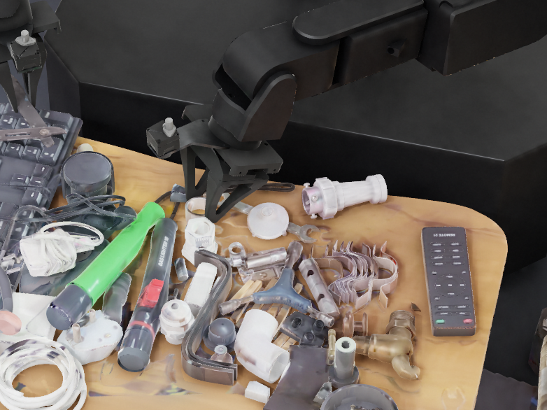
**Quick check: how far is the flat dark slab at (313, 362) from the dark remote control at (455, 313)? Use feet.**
0.5 feet

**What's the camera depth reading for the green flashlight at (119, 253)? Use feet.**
6.6 feet

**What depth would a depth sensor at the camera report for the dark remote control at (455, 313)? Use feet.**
6.6 feet

